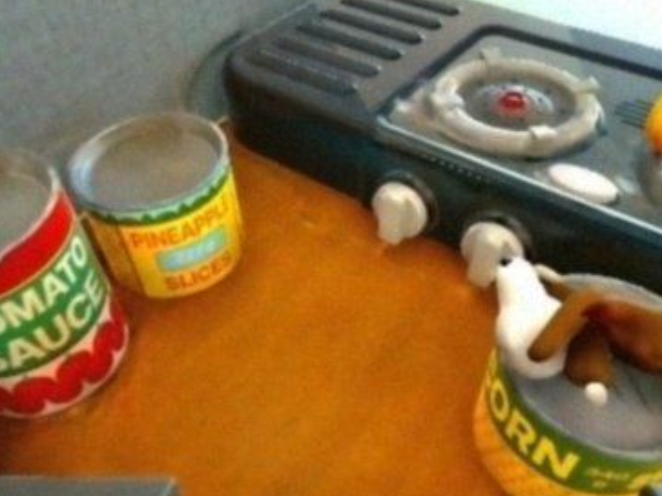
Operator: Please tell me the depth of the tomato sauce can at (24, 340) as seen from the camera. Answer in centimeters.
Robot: Depth: 19.9 centimeters.
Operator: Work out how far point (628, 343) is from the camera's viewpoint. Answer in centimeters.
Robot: The depth is 14.9 centimeters.
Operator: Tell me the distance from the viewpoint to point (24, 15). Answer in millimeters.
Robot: It's about 260 millimeters away.
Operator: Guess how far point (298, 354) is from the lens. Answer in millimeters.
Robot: That's 247 millimeters.
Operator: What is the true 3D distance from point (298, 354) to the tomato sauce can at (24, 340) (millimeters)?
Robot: Roughly 104 millimeters in a straight line.
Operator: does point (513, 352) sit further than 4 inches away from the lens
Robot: yes
